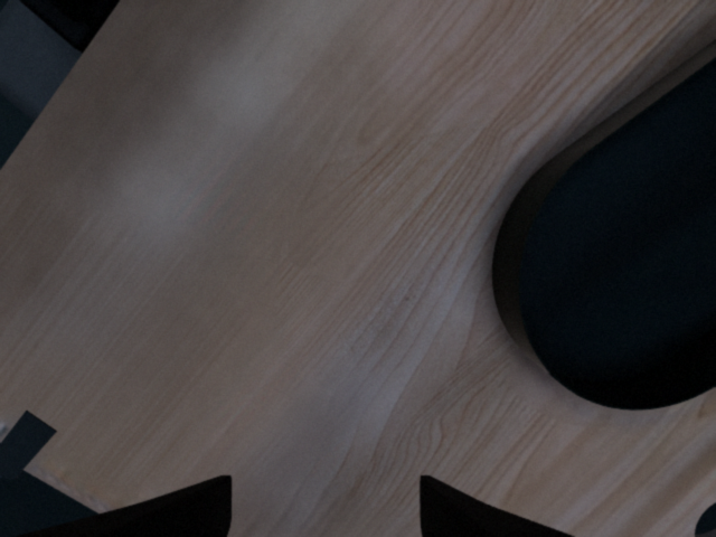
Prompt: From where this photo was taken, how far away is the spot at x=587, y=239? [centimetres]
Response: 20.1 centimetres

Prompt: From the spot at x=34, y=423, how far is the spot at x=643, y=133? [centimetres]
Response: 39.0 centimetres

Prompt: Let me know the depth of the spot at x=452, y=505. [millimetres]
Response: 67 millimetres

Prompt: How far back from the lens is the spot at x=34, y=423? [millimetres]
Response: 199 millimetres

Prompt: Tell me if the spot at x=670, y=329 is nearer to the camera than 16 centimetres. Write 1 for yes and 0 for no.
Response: 0

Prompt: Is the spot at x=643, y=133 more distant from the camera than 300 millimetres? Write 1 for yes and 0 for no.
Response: 0

